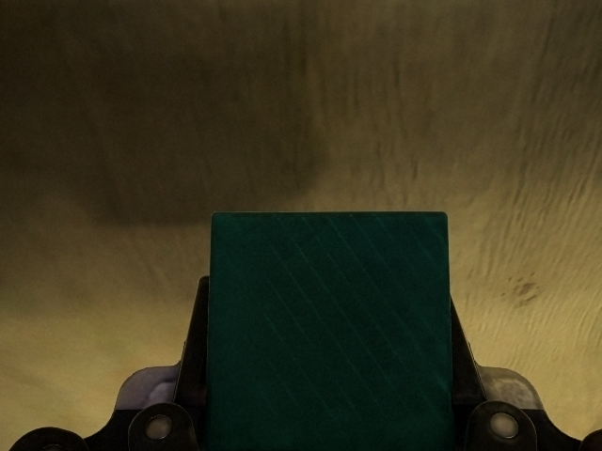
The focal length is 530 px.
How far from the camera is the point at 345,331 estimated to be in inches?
4.25

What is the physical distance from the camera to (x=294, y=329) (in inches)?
4.25

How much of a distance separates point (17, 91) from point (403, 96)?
11.9 cm

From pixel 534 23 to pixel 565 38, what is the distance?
0.011m

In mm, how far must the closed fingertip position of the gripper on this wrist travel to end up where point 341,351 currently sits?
36

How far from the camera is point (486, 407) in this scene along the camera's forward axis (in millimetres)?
100

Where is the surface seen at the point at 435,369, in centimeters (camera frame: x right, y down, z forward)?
(2.7, 2.9, 10.7)

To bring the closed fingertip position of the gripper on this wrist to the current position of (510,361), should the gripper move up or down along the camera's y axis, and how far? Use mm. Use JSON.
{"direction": "down", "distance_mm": 55}

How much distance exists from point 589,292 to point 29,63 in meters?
0.242

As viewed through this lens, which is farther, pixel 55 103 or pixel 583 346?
pixel 583 346

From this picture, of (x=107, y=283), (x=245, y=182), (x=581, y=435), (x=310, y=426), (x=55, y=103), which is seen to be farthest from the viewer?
(x=581, y=435)

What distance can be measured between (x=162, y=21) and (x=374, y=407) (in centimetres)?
11.5

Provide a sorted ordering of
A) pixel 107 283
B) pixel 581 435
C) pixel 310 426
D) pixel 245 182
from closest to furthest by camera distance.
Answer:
pixel 310 426, pixel 245 182, pixel 107 283, pixel 581 435

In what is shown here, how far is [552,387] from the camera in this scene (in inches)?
12.06

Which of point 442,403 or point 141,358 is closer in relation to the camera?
point 442,403

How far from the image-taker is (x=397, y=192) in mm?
194

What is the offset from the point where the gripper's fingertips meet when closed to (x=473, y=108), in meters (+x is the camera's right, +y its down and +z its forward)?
(0.050, -0.056, 0.027)

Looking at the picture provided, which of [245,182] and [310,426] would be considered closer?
[310,426]

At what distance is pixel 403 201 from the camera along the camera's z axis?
0.198 m

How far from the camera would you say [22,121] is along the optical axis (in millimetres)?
169

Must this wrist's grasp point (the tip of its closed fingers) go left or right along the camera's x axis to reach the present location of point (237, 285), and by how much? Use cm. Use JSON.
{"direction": "left", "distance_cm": 1.9}

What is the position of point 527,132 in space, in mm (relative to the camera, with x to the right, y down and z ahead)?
(76, -31, 177)

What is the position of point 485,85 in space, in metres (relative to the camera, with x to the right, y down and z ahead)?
(0.057, -0.044, 0.163)

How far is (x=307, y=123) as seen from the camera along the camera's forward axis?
0.565 feet

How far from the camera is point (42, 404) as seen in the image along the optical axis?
309 mm

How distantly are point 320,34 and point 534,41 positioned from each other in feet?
0.206
